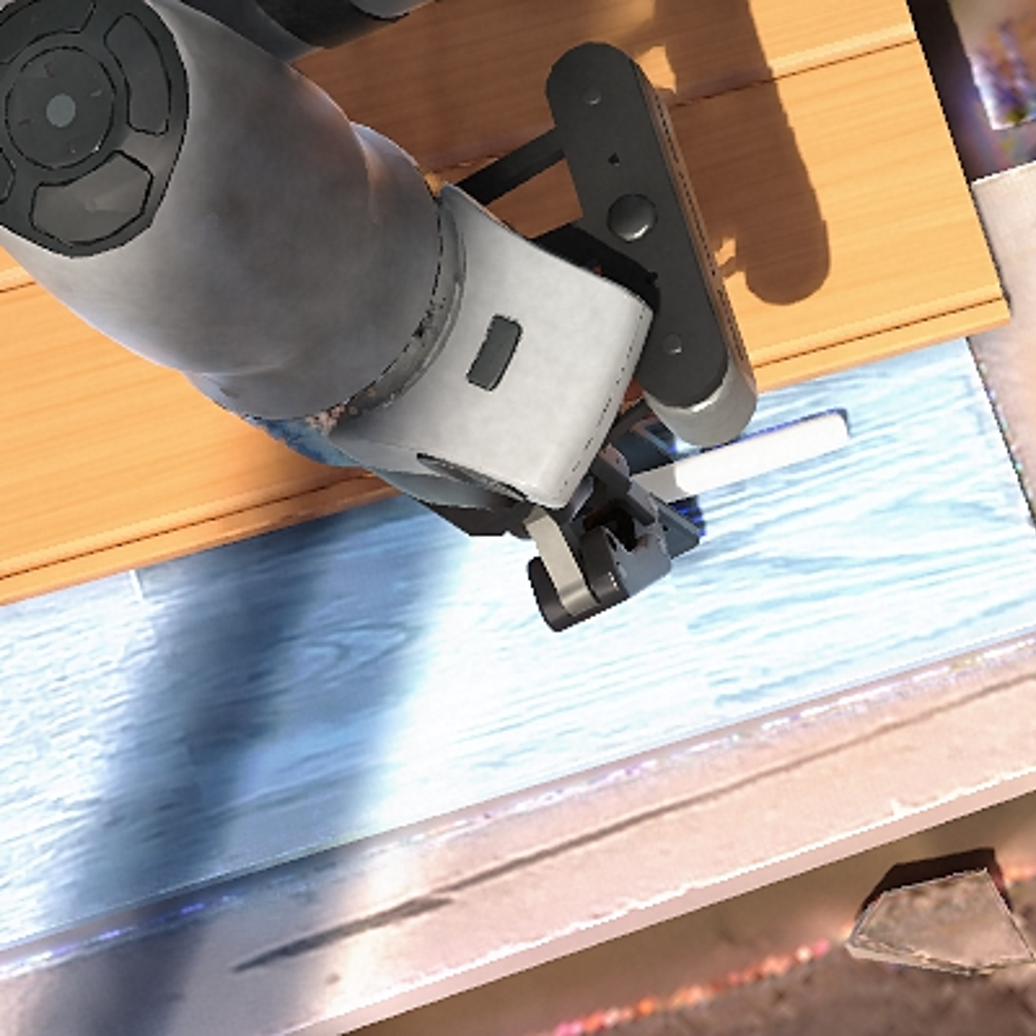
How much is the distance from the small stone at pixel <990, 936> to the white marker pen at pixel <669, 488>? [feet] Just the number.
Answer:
0.6
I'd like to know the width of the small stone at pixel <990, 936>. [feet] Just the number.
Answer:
0.1
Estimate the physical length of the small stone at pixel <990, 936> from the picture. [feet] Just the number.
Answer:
0.2
